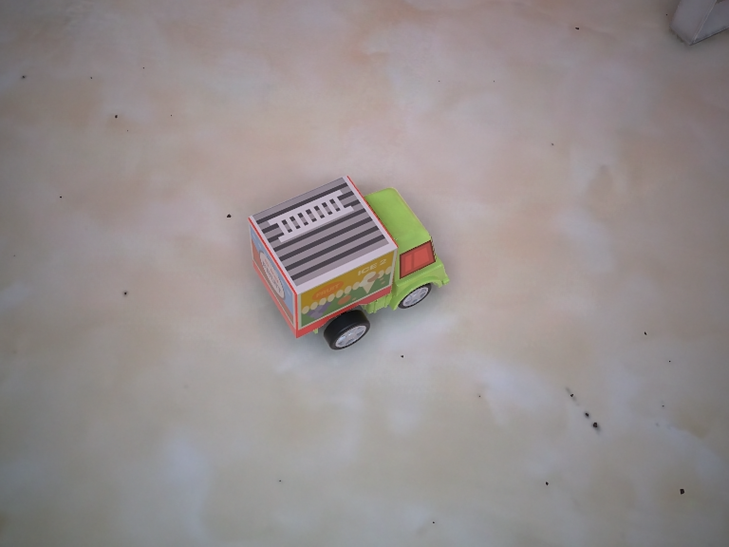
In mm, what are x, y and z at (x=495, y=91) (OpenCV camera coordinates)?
(45, -63, 278)

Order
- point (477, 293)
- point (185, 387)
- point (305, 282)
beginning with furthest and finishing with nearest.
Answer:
point (477, 293) > point (185, 387) > point (305, 282)

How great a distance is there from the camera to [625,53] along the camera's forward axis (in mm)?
292

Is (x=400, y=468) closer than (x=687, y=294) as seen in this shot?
Yes

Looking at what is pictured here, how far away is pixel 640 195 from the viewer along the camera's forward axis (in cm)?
26.0

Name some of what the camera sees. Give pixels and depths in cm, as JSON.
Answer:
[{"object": "toy truck", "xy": [345, 242], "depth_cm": 20.0}]

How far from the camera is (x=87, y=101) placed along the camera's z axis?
264 mm

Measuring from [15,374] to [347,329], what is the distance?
89mm

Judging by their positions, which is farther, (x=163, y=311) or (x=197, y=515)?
(x=163, y=311)

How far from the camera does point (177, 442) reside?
208 millimetres

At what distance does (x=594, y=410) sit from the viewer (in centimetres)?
22.0

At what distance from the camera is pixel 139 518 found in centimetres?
19.7

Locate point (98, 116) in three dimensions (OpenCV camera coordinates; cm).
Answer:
(-8.6, -5.1, 26.1)

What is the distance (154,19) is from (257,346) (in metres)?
0.134

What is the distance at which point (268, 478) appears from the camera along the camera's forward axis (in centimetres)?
20.5

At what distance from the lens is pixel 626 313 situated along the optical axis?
0.237 m

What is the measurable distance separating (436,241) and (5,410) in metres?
0.129

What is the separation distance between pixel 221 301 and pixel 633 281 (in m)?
0.123
